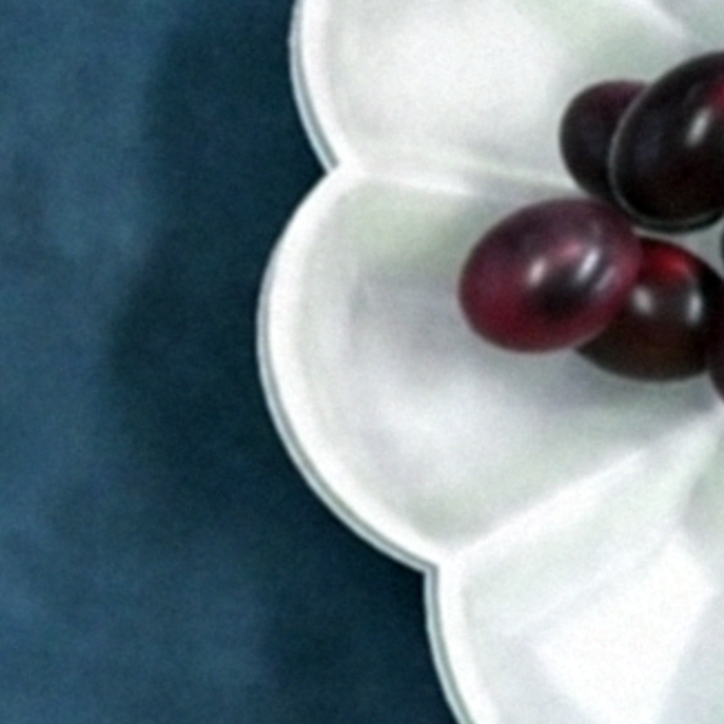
Q1. Is the gap between the camera and the spot at pixel <600, 566> smaller than 30 centimeters?
A1. yes

Q2. How far is the spot at pixel <509, 108> from where the picture was taken (cm)? No need to be exact.
A2. 20 centimeters

Q3. Which sits closer to the camera, the spot at pixel <388, 533> or the spot at pixel <190, 397>, in this frame?
A3. the spot at pixel <388, 533>

Q4. Distance between the spot at pixel <600, 566> and the spot at pixel <190, 397> please
In cm, please. No need to be exact.
A4. 6 centimeters

Q5. is the camera less than 9 centimeters away from the spot at pixel <197, 344>
A5. no

Q6. Length of the straight line joining the spot at pixel <92, 263> and the spot at pixel <362, 301> (cm)? No need to be exact.
A6. 4 centimeters

Q7. I want to know how far the spot at pixel <92, 263> is from the camera. In cm, please. No need to be exact.
A7. 20 centimeters

